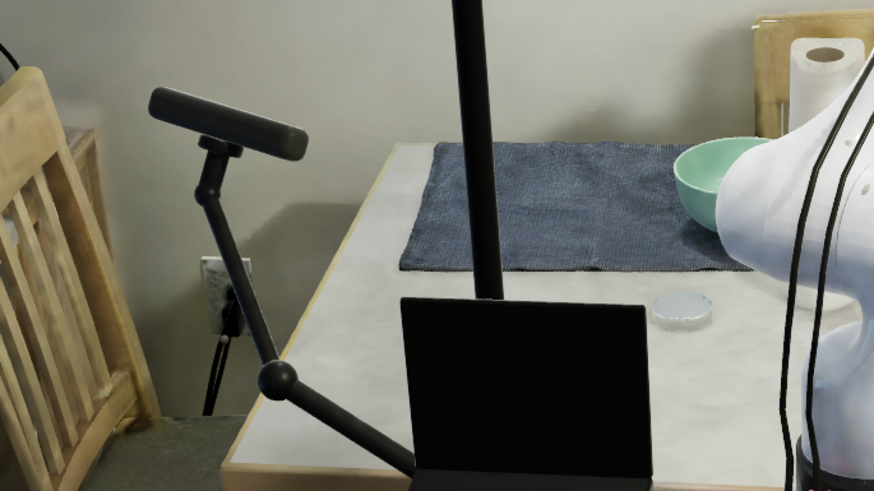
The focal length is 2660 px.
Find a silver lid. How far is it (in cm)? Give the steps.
Location: (693, 315)
Edges: (652, 311), (711, 311)
Apparent size = 711 - 652 = 59 px
Real size: about 6.1 cm
Distance from the camera = focal length * real size / apparent size = 2660 * 6.1 / 59 = 275.0 cm
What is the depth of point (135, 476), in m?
3.137
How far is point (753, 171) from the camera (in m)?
2.077
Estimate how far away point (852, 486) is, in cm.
211.9
